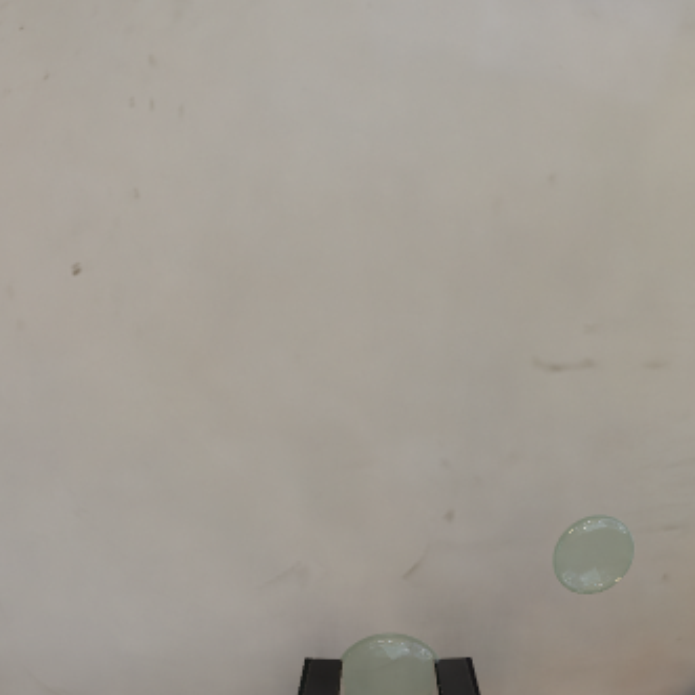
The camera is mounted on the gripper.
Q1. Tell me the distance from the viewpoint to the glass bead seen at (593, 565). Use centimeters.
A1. 11.1 centimetres

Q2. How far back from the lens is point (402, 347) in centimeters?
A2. 11.9 centimetres

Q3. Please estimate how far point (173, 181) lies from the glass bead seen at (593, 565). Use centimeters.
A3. 12.2 centimetres

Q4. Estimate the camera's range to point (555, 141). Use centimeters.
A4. 11.4 centimetres

